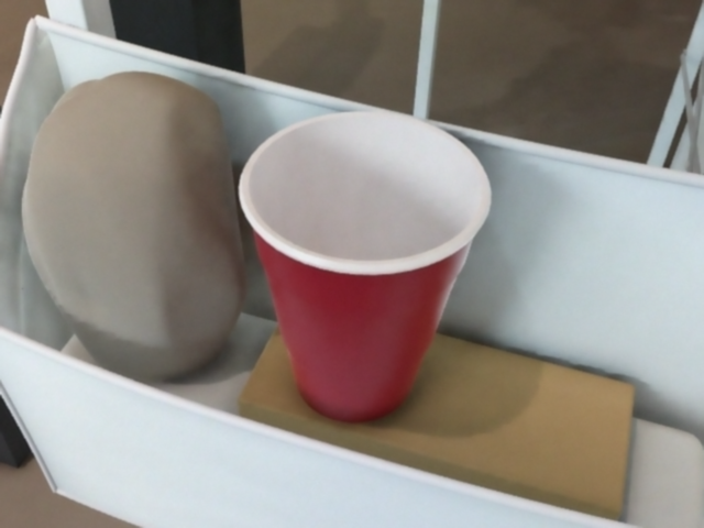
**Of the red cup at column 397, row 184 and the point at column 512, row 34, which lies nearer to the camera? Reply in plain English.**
The closer one is the red cup at column 397, row 184.

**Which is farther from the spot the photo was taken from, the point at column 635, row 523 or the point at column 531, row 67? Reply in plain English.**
I think the point at column 531, row 67.

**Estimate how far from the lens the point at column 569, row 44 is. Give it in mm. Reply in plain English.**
Roughly 1679 millimeters.

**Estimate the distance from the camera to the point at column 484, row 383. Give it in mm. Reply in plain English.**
It's 373 millimeters away.

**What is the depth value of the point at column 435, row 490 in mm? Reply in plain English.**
About 313 millimeters.

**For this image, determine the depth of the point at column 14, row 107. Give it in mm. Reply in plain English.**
Depth: 359 millimeters.

